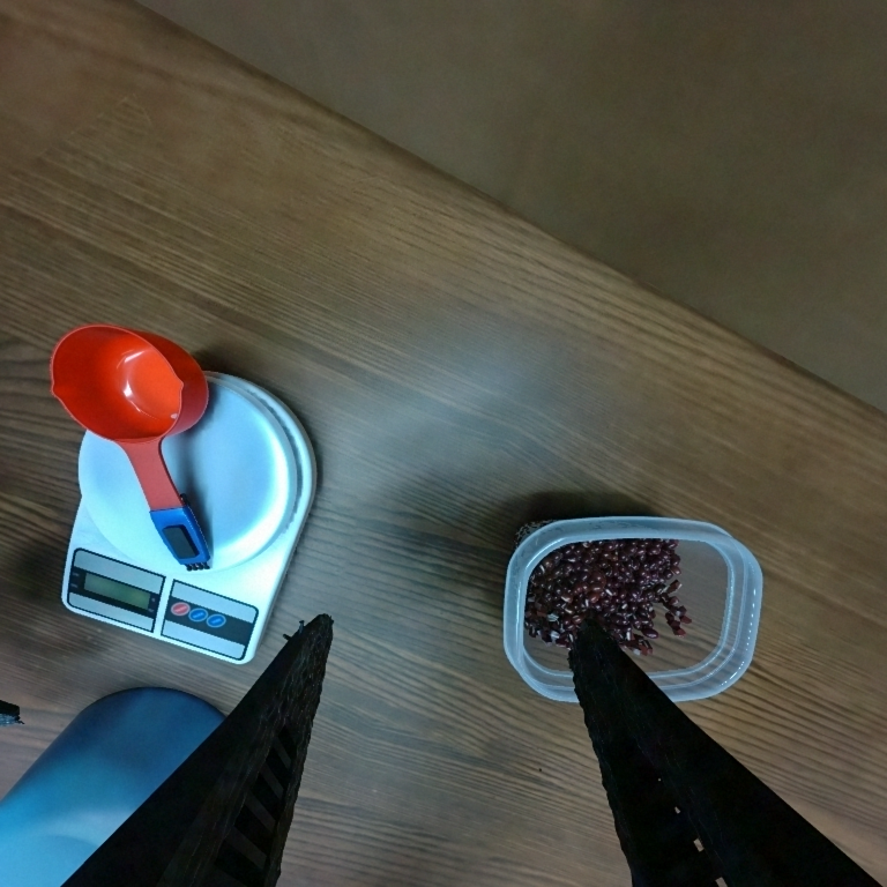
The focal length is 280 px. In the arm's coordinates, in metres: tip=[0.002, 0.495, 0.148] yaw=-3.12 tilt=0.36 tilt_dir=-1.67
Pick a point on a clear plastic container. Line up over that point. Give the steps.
Clear plastic container: at (728, 653)
Spot straight below the gripper: (439, 506)
Error right in the picture: about 0.192 m
Error up in the picture: about -0.082 m
Picture right, in the arm's axes = (cos(yaw), sin(yaw)) = (cos(-3.12), sin(-3.12)) = (-1.000, -0.022)
Picture up, in the arm's axes = (-sin(yaw), cos(yaw)) = (0.022, -1.000)
Move = error right * picture right + error up * picture up = 0.192 * (-1.000, -0.022) + (-0.082) * (0.022, -1.000) = (-0.194, 0.078) m
Goal = tip + move = (0.002, 0.495) + (-0.194, 0.078) = (-0.192, 0.573) m
Length of the move = sqrt((-0.194)^2 + 0.078^2) = 0.209 m
Already lined up (within 0.02 m)? 0.209 >= 0.02, so no
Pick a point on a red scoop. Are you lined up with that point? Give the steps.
Red scoop: at (110, 382)
Spot straight below the gripper: (439, 506)
Error right in the picture: about -0.206 m
Error up in the picture: about 0.099 m
Picture right, in the arm's axes = (cos(yaw), sin(yaw)) = (cos(-3.12), sin(-3.12)) = (-1.000, -0.022)
Picture up, in the arm's axes = (-sin(yaw), cos(yaw)) = (0.022, -1.000)
Move = error right * picture right + error up * picture up = -0.206 * (-1.000, -0.022) + 0.099 * (0.022, -1.000) = (0.208, -0.094) m
Goal = tip + move = (0.002, 0.495) + (0.208, -0.094) = (0.210, 0.401) m
Length of the move = sqrt(0.208^2 + (-0.094)^2) = 0.228 m
Lined up (within 0.02 m)? 0.228 >= 0.02, so no
